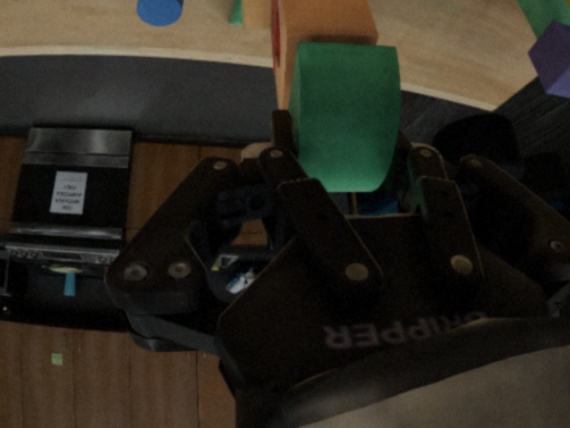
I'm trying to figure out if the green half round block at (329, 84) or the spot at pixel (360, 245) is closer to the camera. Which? the spot at pixel (360, 245)
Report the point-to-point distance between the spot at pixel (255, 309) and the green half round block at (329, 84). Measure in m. 0.081 m
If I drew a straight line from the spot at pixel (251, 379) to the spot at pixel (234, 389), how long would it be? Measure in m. 0.015 m
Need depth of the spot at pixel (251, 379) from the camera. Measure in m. 0.064 m
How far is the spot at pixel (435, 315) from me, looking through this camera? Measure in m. 0.075 m
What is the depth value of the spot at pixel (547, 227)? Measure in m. 0.094 m
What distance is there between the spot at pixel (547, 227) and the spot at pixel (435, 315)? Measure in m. 0.053 m
